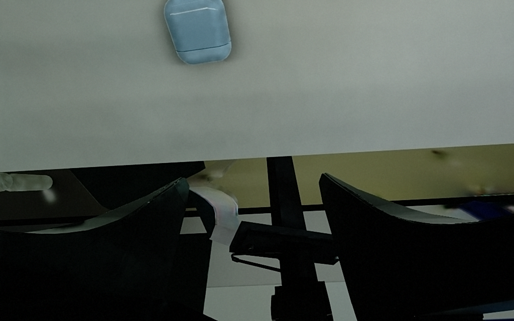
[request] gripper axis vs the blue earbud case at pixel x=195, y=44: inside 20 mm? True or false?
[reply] false
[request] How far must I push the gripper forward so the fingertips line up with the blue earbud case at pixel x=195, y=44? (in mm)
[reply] around 97 mm
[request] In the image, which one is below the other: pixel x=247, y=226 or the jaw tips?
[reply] pixel x=247, y=226
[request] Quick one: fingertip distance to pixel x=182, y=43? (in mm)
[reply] around 117 mm
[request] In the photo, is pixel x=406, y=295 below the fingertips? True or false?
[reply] true
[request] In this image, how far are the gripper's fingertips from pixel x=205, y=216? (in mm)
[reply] around 393 mm
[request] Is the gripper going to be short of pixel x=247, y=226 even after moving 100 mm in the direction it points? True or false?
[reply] false
